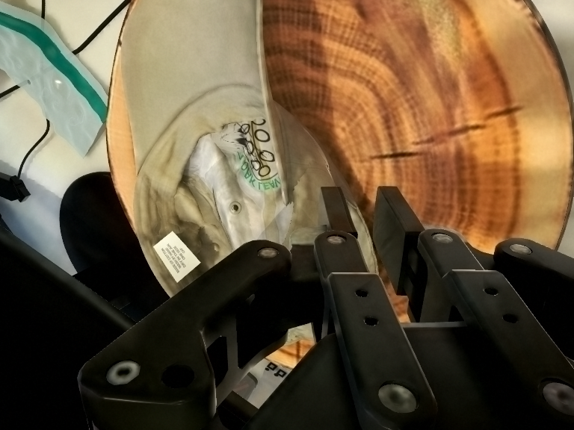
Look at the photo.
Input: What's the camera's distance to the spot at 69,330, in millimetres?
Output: 393 mm
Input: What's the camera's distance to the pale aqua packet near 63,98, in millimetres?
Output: 480 mm
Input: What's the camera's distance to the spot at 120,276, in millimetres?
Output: 534 mm
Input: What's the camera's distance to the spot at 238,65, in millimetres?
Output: 287 mm
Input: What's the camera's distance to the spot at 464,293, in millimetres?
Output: 97 mm
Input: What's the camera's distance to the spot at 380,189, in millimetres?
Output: 162 mm
